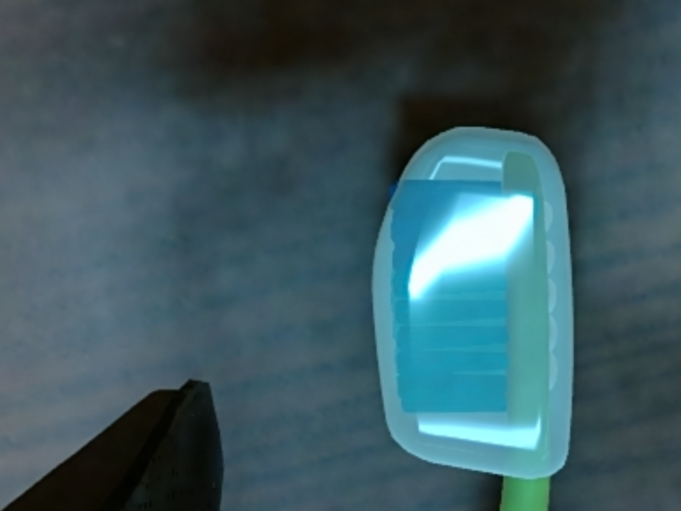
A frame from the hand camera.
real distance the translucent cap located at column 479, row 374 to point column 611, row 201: 2.9cm.
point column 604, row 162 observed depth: 13.2cm.
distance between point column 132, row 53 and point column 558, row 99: 5.0cm.
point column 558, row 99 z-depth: 13.0cm.
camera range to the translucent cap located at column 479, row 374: 12.0cm.
